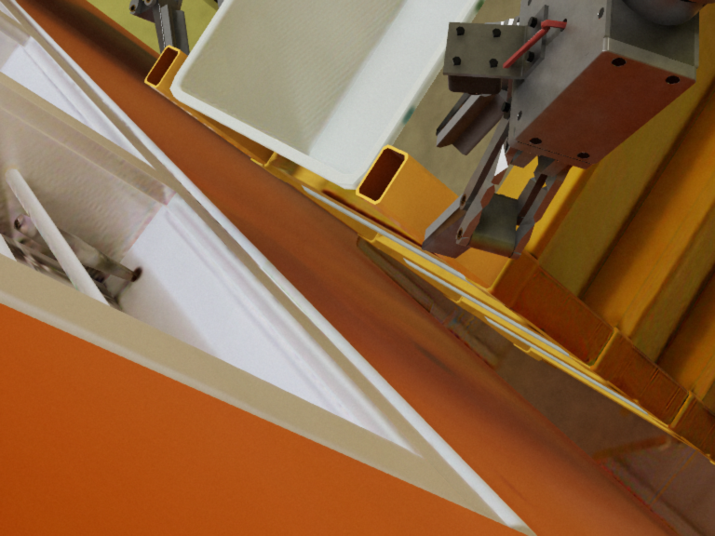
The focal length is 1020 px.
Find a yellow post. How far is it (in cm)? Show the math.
Position in the image: (390, 179)
Edges: (386, 217), (424, 167)
Size in pixels = √((424 − 386)² + (217 − 167)²) = 63 px
Actual size ≈ 3.6 cm
Distance from the camera = focal length × actual size ÷ size in pixels = 1020 × 3.6 ÷ 63 = 58.3 cm
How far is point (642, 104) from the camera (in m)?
0.40
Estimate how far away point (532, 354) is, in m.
1.16
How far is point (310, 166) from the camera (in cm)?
61.8
